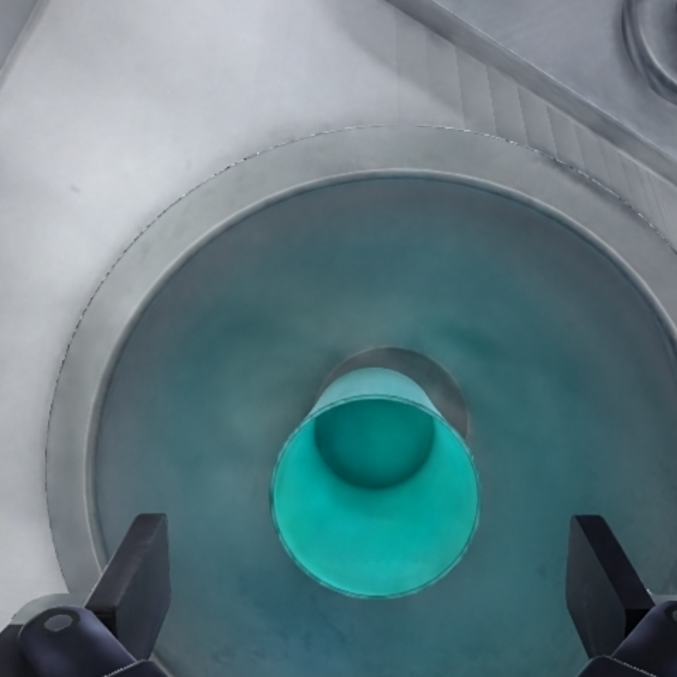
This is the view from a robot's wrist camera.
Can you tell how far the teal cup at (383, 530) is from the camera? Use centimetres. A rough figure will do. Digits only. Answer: 22
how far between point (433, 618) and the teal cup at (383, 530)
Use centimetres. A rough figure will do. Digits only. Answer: 4
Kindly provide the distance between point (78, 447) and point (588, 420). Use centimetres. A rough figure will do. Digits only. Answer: 14
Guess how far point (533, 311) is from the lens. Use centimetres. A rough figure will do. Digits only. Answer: 23
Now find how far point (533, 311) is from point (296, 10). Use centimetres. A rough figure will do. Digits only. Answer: 10
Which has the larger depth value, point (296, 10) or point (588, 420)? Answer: point (588, 420)
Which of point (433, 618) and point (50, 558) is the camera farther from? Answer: point (433, 618)
